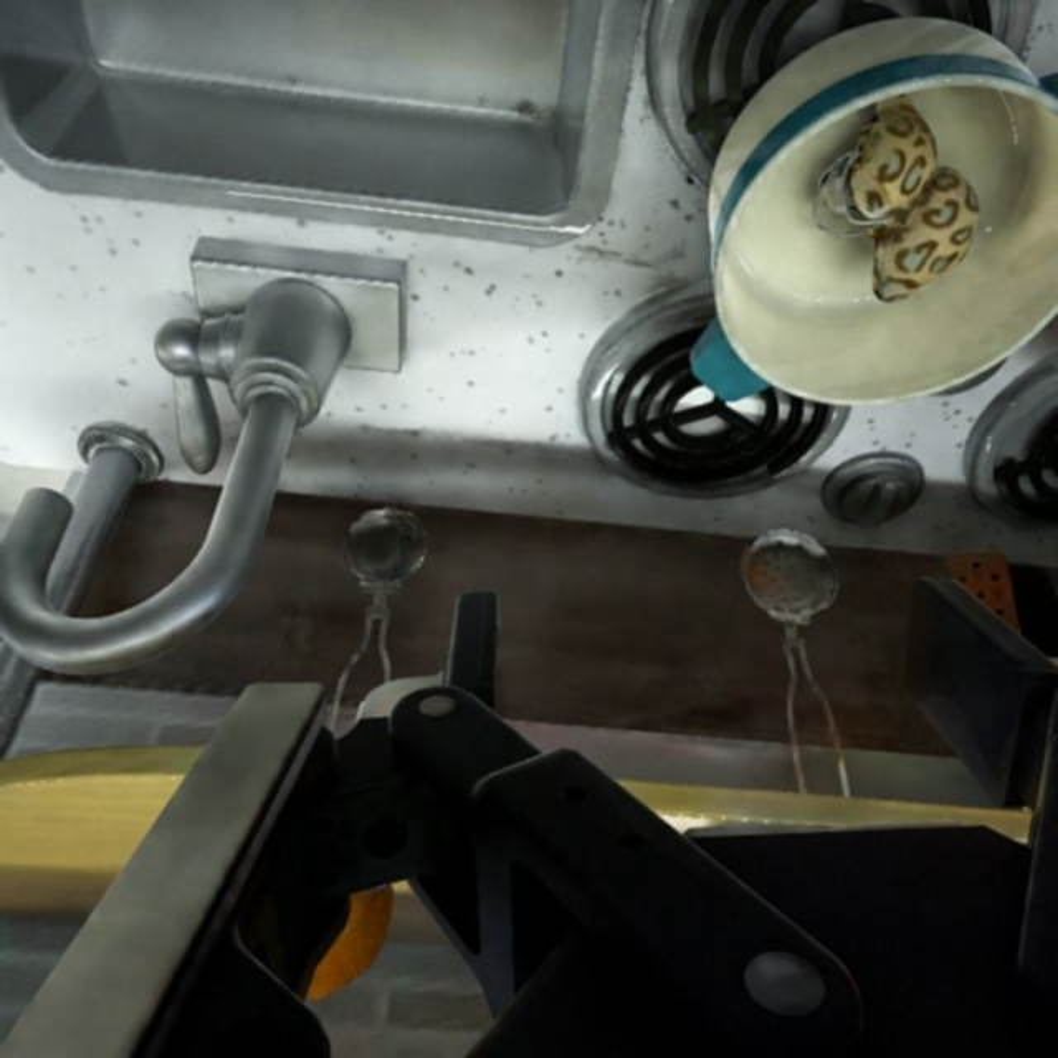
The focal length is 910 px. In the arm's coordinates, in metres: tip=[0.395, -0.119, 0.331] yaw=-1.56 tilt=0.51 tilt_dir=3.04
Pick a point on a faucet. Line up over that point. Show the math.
Faucet: pixel (273, 347)
Spot straight below the gripper: (640, 57)
Offset right in the picture ≈ -0.141 m
Offset up in the picture ≈ -0.085 m
Picture right, in the arm's axes = (cos(yaw), sin(yaw)) = (cos(-1.56), sin(-1.56)) = (0.011, -1.000)
Picture up, in the arm's axes = (-sin(yaw), cos(yaw)) = (1.000, 0.011)
Move = offset right × picture right + offset up × picture up = -0.141 × (0.011, -1.000) + (-0.085) × (1.000, 0.011) = (-0.087, 0.140) m
New position = tip + move = (0.395, -0.119) + (-0.087, 0.140) = (0.308, 0.021) m
Distance to move = √((-0.087)² + 0.140²) = 0.165 m
Already lined up (within 0.02 m)? 0.165 ≥ 0.02, so no
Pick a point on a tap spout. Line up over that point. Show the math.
Tap spout: pixel (68, 637)
Spot straight below the gripper: (640, 57)
Offset right in the picture ≈ -0.185 m
Offset up in the picture ≈ -0.107 m
Picture right, in the arm's axes = (cos(yaw), sin(yaw)) = (cos(-1.56), sin(-1.56)) = (0.011, -1.000)
Picture up, in the arm's axes = (-sin(yaw), cos(yaw)) = (1.000, 0.011)
Move = offset right × picture right + offset up × picture up = -0.185 × (0.011, -1.000) + (-0.107) × (1.000, 0.011) = (-0.109, 0.184) m
New position = tip + move = (0.395, -0.119) + (-0.109, 0.184) = (0.286, 0.065) m
Distance to move = √((-0.109)² + 0.184²) = 0.214 m
Already lined up (within 0.02 m)? 0.214 ≥ 0.02, so no
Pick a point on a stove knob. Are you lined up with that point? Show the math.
Stove knob: pixel (873, 506)
Spot straight below the gripper: (640, 57)
Offset right in the picture ≈ 0.141 m
Offset up in the picture ≈ -0.221 m
Picture right, in the arm's axes = (cos(yaw), sin(yaw)) = (cos(-1.56), sin(-1.56)) = (0.011, -1.000)
Picture up, in the arm's axes = (-sin(yaw), cos(yaw)) = (1.000, 0.011)
Move = offset right × picture right + offset up × picture up = 0.141 × (0.011, -1.000) + (-0.221) × (1.000, 0.011) = (-0.219, -0.143) m
New position = tip + move = (0.395, -0.119) + (-0.219, -0.143) = (0.176, -0.262) m
Distance to move = √((-0.219)² + (-0.143)²) = 0.262 m
Lined up (within 0.02 m)? 0.262 ≥ 0.02, so no
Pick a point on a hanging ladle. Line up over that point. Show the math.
Hanging ladle: pixel (389, 559)
Spot straight below the gripper: (640, 57)
Offset right in the picture ≈ -0.106 m
Offset up in the picture ≈ -0.194 m
Picture right, in the arm's axes = (cos(yaw), sin(yaw)) = (cos(-1.56), sin(-1.56)) = (0.011, -1.000)
Picture up, in the arm's axes = (-sin(yaw), cos(yaw)) = (1.000, 0.011)
Move = offset right × picture right + offset up × picture up = -0.106 × (0.011, -1.000) + (-0.194) × (1.000, 0.011) = (-0.195, 0.104) m
New position = tip + move = (0.395, -0.119) + (-0.195, 0.104) = (0.200, -0.015) m
Distance to move = √((-0.195)² + 0.104²) = 0.221 m
Already lined up (within 0.02 m)? 0.221 ≥ 0.02, so no
